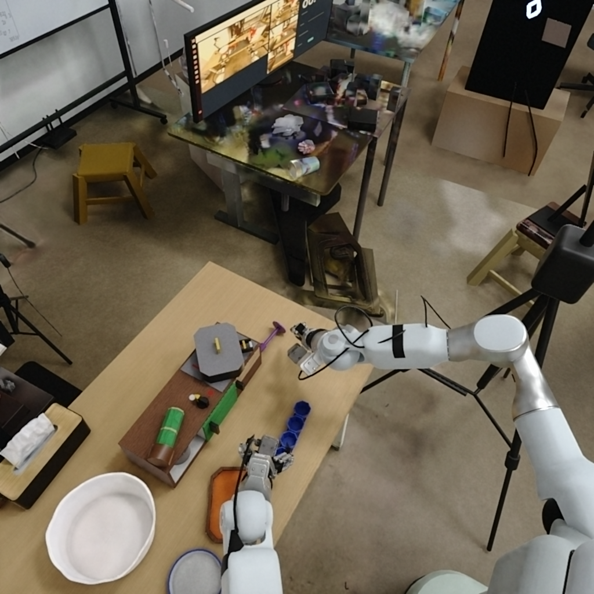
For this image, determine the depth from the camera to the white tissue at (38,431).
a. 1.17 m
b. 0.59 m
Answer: a
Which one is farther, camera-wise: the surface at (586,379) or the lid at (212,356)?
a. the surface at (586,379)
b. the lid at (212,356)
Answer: a
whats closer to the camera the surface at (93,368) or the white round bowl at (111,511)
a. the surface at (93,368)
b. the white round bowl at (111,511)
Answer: b
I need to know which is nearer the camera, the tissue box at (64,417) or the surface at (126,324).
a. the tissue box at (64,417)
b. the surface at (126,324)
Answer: a
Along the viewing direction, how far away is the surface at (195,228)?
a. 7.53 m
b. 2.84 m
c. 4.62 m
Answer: b
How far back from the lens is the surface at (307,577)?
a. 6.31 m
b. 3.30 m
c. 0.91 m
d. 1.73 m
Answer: d
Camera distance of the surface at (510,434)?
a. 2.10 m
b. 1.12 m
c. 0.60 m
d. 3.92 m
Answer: a
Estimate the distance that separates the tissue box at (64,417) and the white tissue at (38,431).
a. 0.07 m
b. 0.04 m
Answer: a
